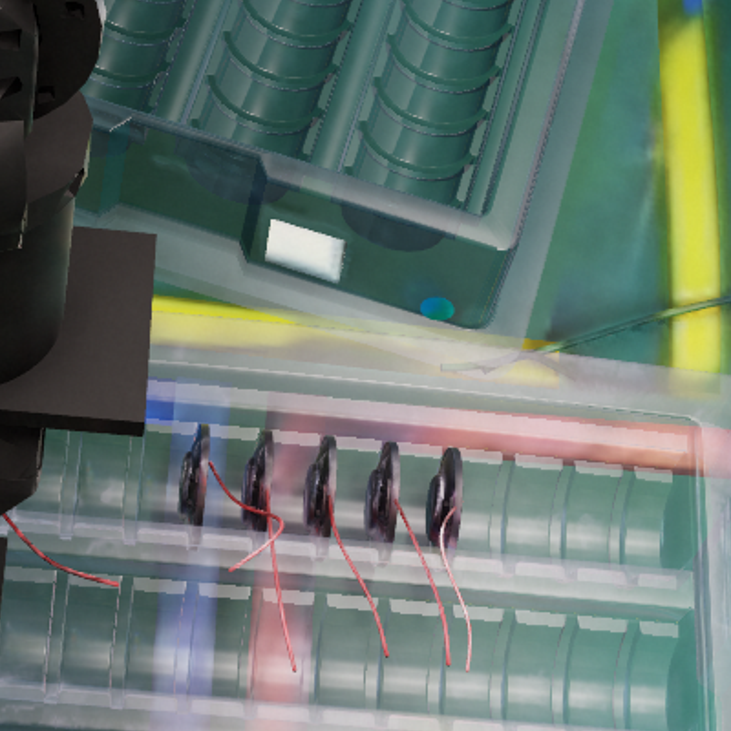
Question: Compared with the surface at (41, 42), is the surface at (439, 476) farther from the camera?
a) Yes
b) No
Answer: a)

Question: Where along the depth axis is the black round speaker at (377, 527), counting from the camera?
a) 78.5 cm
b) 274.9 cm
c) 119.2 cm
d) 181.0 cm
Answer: a)

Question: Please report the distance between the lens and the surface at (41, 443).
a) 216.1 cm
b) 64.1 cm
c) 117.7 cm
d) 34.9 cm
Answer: b)

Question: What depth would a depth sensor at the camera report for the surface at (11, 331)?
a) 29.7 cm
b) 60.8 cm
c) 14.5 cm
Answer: b)

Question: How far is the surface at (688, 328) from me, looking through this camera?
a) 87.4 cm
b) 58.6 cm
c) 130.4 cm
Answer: a)

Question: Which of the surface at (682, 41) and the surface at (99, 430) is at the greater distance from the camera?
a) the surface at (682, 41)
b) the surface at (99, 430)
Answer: a)

